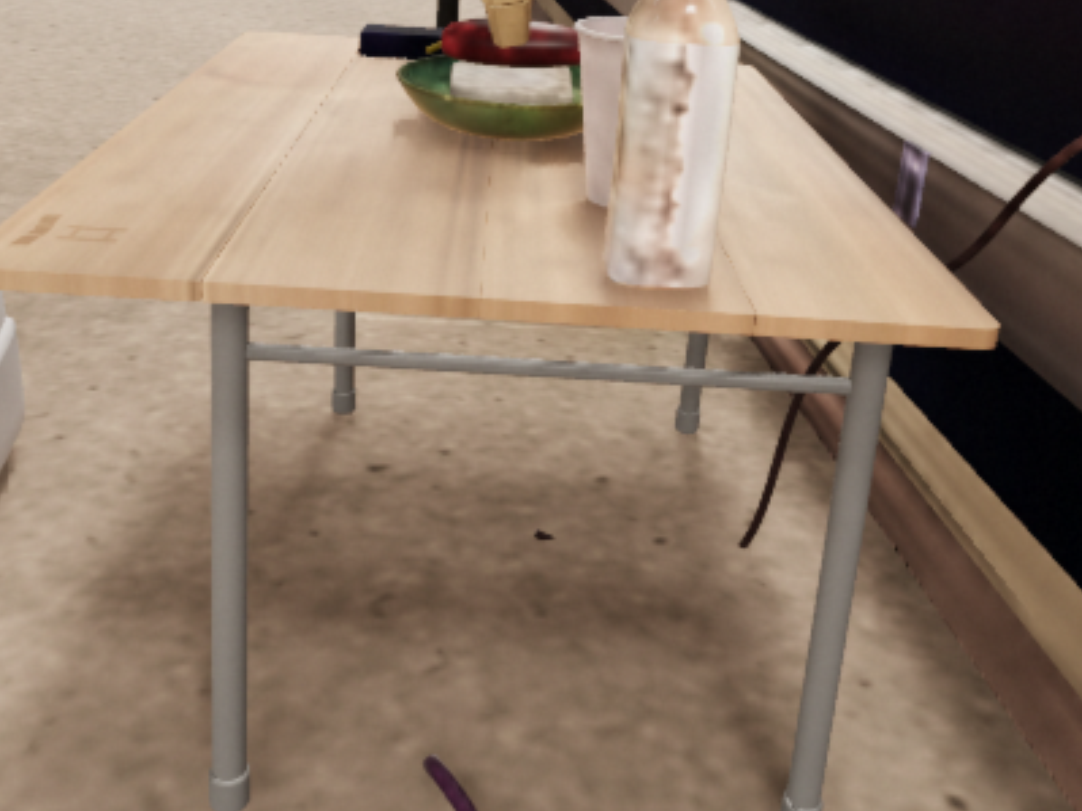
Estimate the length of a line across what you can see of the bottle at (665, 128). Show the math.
Real size: about 6.3 cm
Endpoints: (618, 124), (729, 135)
Size in pixels = sqrt((729 - 618)^2 + (135 - 124)^2) = 112 px
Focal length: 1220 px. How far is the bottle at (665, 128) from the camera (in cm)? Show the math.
Distance = focal length * real size / size in pixels = 1220 * 6.3 / 112 = 68.6 cm
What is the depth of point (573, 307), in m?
0.696
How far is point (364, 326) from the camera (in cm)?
176.9
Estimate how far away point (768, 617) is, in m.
1.174
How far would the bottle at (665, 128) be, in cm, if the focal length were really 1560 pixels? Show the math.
Distance = focal length * real size / size in pixels = 1560 * 6.3 / 112 = 87.8 cm
